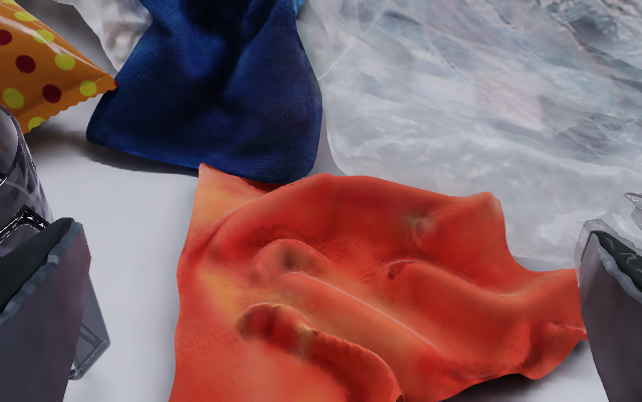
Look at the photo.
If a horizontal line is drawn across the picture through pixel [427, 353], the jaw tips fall above it.
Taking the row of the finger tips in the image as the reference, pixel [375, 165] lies above it.
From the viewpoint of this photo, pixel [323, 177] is 32 centimetres away.
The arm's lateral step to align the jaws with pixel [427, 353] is 4 centimetres right.
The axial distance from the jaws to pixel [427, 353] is 9 centimetres.
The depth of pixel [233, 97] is 38 centimetres.
